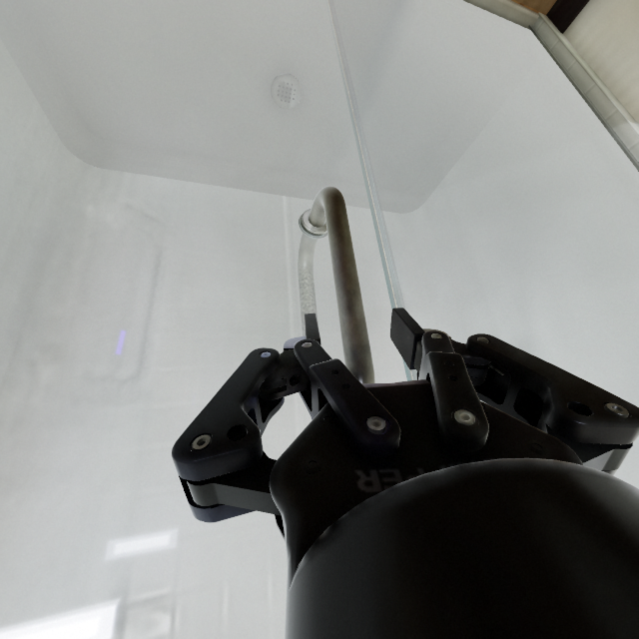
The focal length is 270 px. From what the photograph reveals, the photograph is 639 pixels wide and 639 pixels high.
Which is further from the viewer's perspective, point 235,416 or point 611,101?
point 611,101

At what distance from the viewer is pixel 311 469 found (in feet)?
0.228

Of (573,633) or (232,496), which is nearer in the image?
(573,633)

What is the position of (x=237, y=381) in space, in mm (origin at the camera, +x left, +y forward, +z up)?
(30, 100, -23)

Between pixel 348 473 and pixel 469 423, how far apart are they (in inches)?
1.39

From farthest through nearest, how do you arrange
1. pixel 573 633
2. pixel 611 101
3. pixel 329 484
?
pixel 611 101 → pixel 329 484 → pixel 573 633

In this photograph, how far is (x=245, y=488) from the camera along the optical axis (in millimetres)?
72

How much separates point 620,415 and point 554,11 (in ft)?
4.635

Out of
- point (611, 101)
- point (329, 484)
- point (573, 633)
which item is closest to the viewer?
point (573, 633)

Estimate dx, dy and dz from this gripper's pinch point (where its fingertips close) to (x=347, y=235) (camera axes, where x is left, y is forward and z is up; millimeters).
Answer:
(-1, 40, 69)

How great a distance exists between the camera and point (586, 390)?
0.292 ft

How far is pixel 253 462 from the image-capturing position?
7.6 cm

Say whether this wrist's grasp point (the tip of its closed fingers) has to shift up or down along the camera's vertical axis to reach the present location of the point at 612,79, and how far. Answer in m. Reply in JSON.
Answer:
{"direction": "up", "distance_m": 0.637}

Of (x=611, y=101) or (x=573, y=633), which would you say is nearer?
(x=573, y=633)

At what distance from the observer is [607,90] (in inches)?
28.03

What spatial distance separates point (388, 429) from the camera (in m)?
0.073

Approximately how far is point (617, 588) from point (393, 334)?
0.143 metres

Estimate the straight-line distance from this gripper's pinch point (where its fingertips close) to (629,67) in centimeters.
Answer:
111.9

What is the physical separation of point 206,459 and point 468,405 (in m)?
0.075

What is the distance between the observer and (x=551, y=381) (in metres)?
0.094

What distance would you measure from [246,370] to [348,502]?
6.1 centimetres

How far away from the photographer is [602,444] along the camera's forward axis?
0.266 feet

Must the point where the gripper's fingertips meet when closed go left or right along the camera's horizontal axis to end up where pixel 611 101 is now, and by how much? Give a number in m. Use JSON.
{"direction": "right", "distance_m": 0.722}

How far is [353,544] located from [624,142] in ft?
3.530

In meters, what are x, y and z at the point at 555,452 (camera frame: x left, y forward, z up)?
(-0.063, 0.072, -0.036)

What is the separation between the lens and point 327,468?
0.229 ft

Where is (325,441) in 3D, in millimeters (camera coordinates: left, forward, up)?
(-2, 78, -35)
